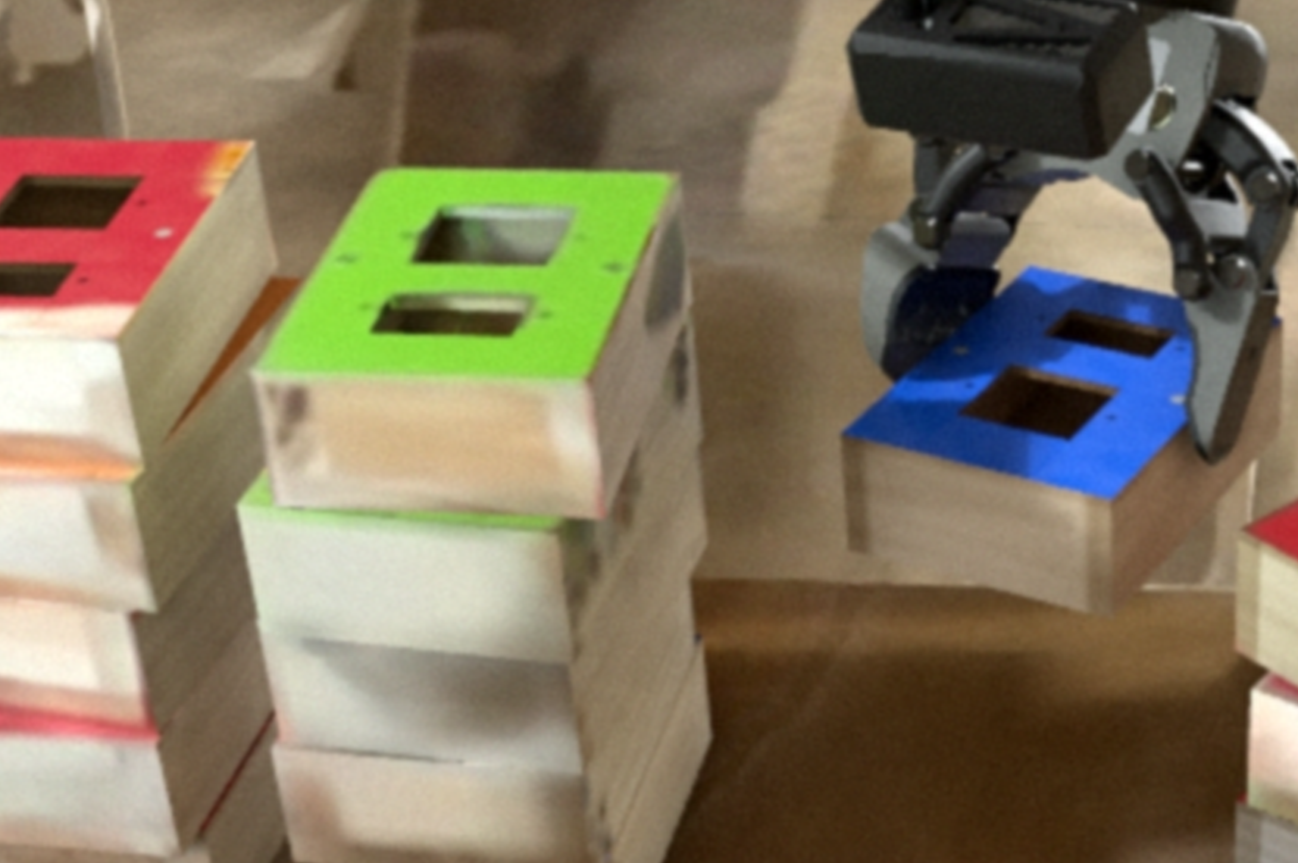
How wide is the green block at x=414, y=404 from the gripper's point of view? Report lengths in meters. Leave out the unit.
=> 0.106
